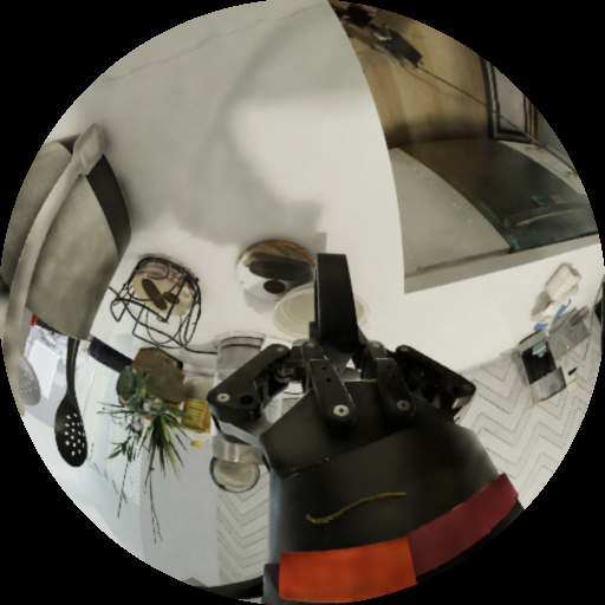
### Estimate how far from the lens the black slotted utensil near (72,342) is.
12.9 centimeters

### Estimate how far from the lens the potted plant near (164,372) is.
47.4 centimeters

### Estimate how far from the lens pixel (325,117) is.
11.7 centimeters

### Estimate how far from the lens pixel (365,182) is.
16.2 centimeters

